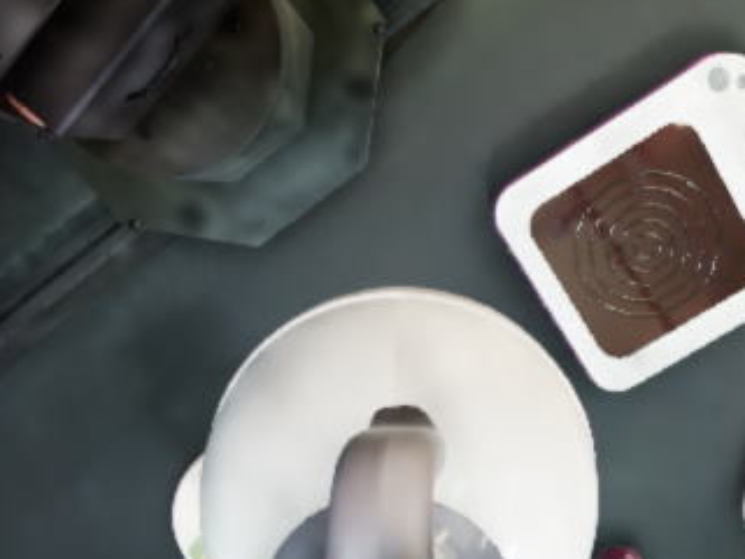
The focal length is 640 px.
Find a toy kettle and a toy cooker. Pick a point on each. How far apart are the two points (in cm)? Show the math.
Toy kettle: pixel (429, 394), depth ~ 15.5 cm
Toy cooker: pixel (618, 266), depth ~ 39.7 cm
Offset in the image plane ~ 12.8 cm
Depth offset = 39.7 - 15.5 = 24.2 cm
Total distance = sqrt(offset in the image plane**2 + depth offset**2) = sqrt(12.8**2 + 24.2**2) = 27.4 cm
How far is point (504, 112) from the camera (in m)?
0.41
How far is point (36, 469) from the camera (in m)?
0.47
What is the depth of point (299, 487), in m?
0.15
